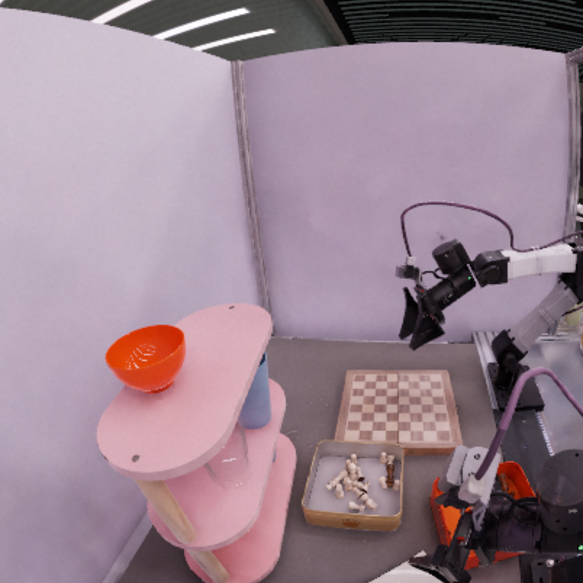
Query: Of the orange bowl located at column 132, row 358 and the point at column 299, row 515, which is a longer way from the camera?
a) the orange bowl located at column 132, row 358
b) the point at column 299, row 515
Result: b) the point at column 299, row 515
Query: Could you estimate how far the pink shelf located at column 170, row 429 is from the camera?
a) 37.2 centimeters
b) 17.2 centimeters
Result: a) 37.2 centimeters
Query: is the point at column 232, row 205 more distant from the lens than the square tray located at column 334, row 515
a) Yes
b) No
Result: a) Yes
